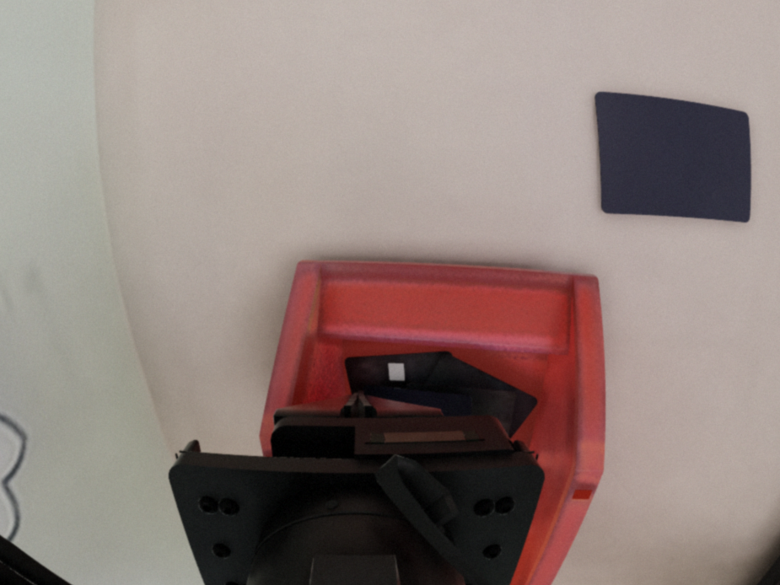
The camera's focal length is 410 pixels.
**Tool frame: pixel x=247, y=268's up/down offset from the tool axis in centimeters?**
Around 6.5 centimeters up, I think.

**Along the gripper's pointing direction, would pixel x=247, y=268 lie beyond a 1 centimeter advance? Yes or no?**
Yes.

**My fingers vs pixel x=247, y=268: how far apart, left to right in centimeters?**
Estimate: 5.8 centimeters left.

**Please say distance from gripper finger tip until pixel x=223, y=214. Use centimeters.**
12.0 centimeters away.

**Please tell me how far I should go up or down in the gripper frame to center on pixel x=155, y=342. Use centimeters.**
Estimate: 1.5 centimeters up.

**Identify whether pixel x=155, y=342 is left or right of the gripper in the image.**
Should be left.

